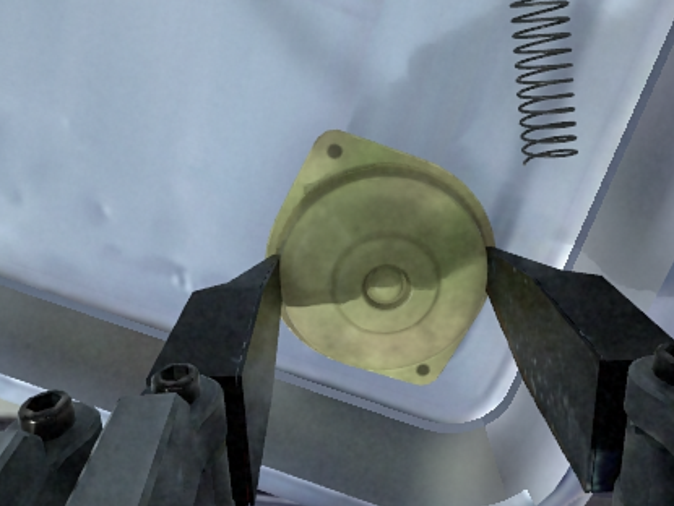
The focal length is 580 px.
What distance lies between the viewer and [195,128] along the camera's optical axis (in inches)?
5.73

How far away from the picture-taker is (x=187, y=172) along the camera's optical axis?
15.0 centimetres

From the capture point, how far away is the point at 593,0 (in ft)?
0.396

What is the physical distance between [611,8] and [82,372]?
15.4 cm

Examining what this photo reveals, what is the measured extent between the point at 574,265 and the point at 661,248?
2.5 centimetres

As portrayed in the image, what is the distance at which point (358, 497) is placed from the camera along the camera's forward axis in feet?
0.479

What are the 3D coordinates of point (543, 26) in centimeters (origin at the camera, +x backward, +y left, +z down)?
(-12.4, -4.5, -5.0)

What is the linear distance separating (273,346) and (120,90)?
0.081 metres

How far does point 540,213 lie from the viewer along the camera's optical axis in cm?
13.9

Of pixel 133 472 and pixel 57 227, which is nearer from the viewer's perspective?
pixel 133 472

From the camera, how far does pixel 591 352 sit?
76 millimetres

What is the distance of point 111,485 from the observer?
4.5 cm

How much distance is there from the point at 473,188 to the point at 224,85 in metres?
0.066

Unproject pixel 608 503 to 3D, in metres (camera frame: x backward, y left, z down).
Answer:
(-0.166, -0.075, 0.069)

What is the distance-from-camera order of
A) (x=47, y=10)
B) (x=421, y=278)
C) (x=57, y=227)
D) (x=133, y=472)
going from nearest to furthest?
(x=133, y=472) < (x=421, y=278) < (x=47, y=10) < (x=57, y=227)

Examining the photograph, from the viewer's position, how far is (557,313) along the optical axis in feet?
0.284

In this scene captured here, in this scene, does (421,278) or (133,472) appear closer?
(133,472)
